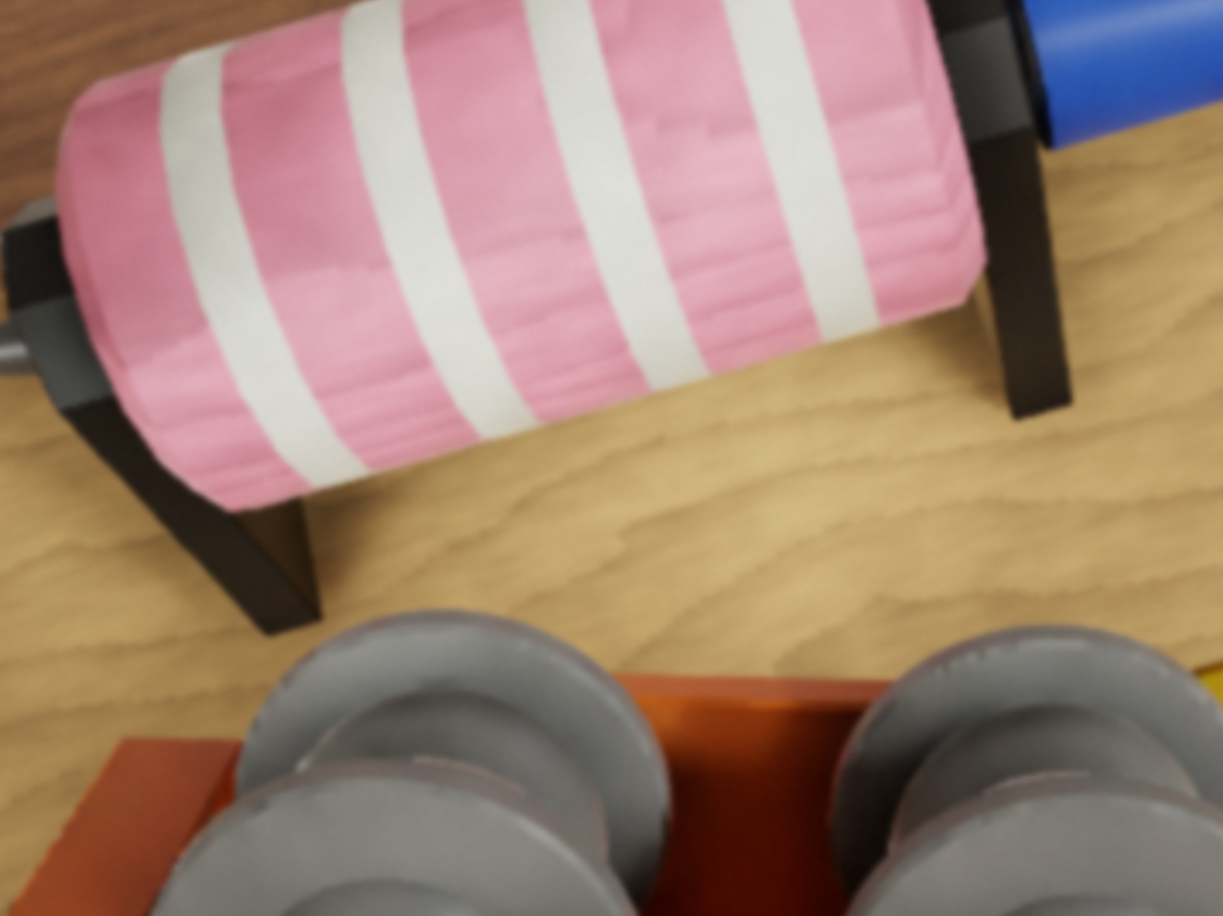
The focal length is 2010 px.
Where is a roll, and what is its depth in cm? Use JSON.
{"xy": [773, 193], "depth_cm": 12.4}
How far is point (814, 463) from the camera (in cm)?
15.9
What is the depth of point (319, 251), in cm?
12.4
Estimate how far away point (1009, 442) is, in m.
0.16
